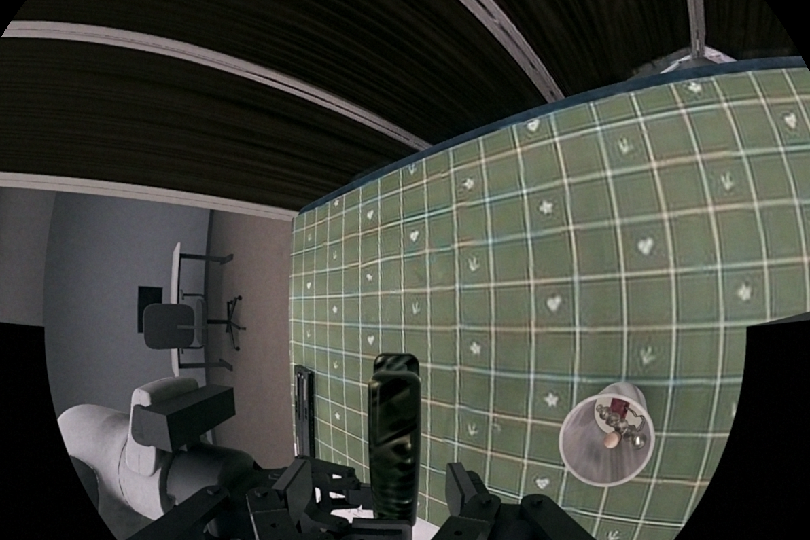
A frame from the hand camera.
Does the black stapler near (x=402, y=486) lie left or right of the jaws? Tell me briefly.
Answer: Right, that's it.
Would you say the point at (x=688, y=185) is less than 70 centimeters from the gripper's fingertips? Return a boolean.
Answer: True
In the image seen by the wrist camera, must the arm shift upward or downward to aim at the black stapler near (x=402, y=486)? Tell me briefly.
Answer: Direction: down.
Is the beaded metallic rod on the left or right of the gripper as seen in the photo? Tell me briefly.
Answer: Right, judging by the image.
